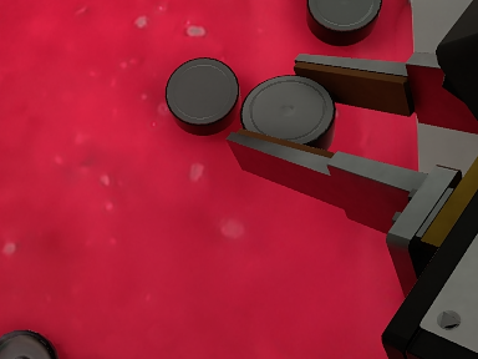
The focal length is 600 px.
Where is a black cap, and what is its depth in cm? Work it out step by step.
Pixel: (203, 91)
Opposite edges: (203, 57), (203, 135)
Apparent size = 135 − 57 = 78 px
True size ≈ 3.7 cm
Distance from the camera = focal length × true size / apparent size = 600 × 3.7 / 78 = 28.5 cm
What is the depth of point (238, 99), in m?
0.273
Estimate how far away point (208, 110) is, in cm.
27.2
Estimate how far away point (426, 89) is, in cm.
19.2
